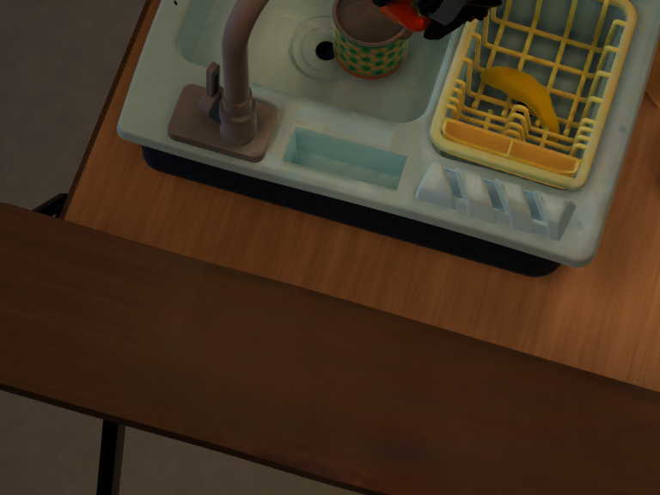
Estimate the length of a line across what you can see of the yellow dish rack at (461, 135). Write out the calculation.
True size ≈ 13.2 cm
Opposite edges: (455, 50), (612, 100)
Size in the image = √((612 − 455)² + (100 − 50)²) = 165 px
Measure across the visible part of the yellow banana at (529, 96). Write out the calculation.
True size ≈ 6.8 cm
Opposite edges: (492, 67), (557, 118)
Size in the image = √((557 − 492)² + (118 − 67)²) = 83 px
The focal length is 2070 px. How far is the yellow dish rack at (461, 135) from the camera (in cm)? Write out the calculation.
Depth = focal length × true size / size in the image = 2070 × 13.2 / 165 = 165.6 cm
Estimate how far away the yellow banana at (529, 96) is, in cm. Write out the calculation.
Depth = focal length × true size / size in the image = 2070 × 6.8 / 83 = 169.6 cm
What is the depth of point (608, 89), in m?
1.650
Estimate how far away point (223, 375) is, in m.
1.523
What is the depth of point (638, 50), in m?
1.676
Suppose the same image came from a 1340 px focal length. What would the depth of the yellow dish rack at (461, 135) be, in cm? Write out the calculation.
Depth = focal length × true size / size in the image = 1340 × 13.2 / 165 = 107.2 cm
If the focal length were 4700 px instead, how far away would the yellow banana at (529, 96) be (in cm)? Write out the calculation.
Depth = focal length × true size / size in the image = 4700 × 6.8 / 83 = 385.1 cm
